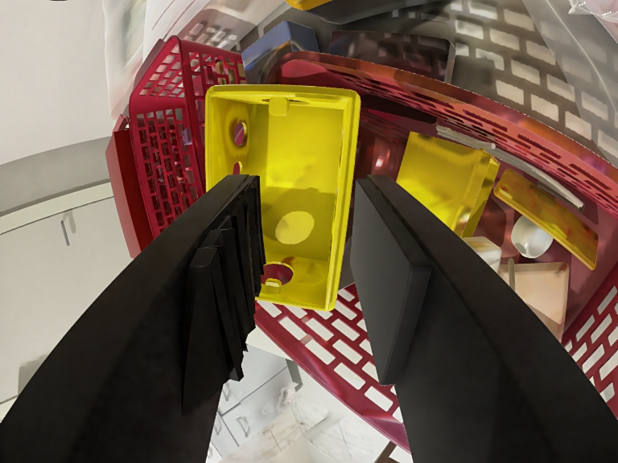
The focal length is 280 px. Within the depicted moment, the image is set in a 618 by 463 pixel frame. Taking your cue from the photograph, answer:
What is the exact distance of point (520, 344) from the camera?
2.0cm

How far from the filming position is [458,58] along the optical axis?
5.34 inches

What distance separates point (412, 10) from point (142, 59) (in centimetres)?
30.3

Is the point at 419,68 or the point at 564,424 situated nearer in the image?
the point at 564,424

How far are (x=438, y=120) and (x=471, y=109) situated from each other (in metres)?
0.075

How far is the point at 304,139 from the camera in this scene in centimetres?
14.1

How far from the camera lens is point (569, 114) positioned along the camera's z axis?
102 millimetres

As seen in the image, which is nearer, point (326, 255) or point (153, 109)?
point (326, 255)

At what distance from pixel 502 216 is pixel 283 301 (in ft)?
0.430

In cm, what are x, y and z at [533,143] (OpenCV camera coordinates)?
(8.2, -3.2, 7.8)

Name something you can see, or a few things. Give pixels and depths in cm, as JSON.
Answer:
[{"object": "yellow rectangular cover", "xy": [536, 208], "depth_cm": 11.2}, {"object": "yellow box", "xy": [312, 133], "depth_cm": 13.9}, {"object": "red basket", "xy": [196, 151], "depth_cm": 20.1}, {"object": "thin curved strip", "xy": [464, 137], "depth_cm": 12.3}]

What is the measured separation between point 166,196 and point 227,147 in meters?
0.282

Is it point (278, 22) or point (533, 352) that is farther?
point (278, 22)

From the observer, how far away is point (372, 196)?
0.199 feet

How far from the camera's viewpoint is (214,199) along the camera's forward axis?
5.5cm

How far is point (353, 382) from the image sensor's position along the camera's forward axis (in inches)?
57.79

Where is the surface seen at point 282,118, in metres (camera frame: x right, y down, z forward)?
(-0.014, -0.058, 0.138)

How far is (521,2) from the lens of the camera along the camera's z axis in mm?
93
